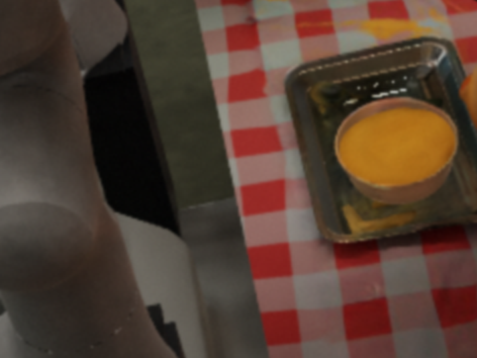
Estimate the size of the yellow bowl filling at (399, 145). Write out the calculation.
Real size ≈ 10.9 cm
Endpoints: (340, 145), (454, 145)
Size in pixels = 454 − 340 = 114 px
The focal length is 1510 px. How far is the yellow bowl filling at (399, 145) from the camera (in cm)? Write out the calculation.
Depth = focal length × real size / size in pixels = 1510 × 10.9 / 114 = 144.4 cm
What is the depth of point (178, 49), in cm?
276.7
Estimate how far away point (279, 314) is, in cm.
139.4
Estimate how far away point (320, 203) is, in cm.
146.0
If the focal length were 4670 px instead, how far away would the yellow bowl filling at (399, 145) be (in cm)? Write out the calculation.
Depth = focal length × real size / size in pixels = 4670 × 10.9 / 114 = 446.5 cm
